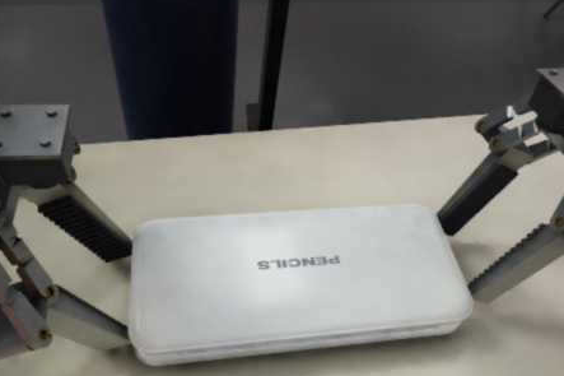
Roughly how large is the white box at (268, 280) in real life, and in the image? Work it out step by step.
Physical span: about 19.8 cm
Edges: (130, 295), (455, 260)
Span in the image = sqrt((455 - 130)^2 + (295 - 260)^2) = 327 px
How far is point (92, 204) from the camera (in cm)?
25.4
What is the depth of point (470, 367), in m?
0.28
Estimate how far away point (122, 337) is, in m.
0.24
